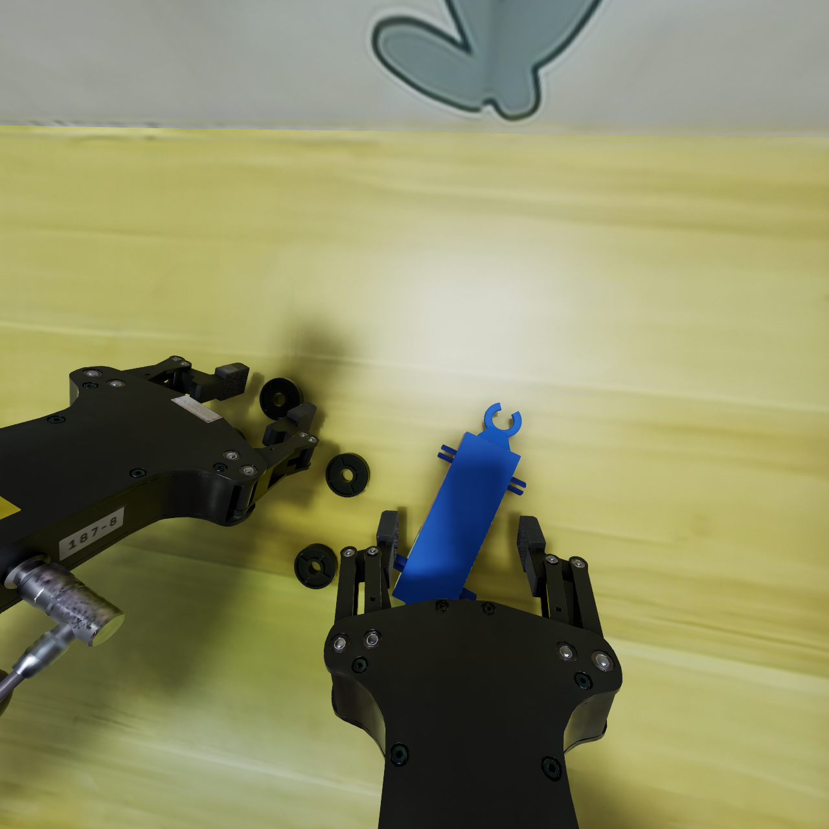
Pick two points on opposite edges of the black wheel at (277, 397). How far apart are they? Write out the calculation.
True size ~ 2.7 cm
Edges: (261, 409), (297, 384)
Size in the image = sqrt((297 - 261)**2 + (409 - 384)**2) = 44 px
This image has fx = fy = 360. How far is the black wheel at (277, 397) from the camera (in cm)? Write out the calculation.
Distance = focal length * true size / size in the image = 360 * 2.7 / 44 = 22.1 cm
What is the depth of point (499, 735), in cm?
9.1
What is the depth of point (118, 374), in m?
0.155
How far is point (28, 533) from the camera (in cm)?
9.1
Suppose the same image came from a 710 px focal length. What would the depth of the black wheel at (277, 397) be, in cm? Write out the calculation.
Distance = focal length * true size / size in the image = 710 * 2.7 / 44 = 43.6 cm
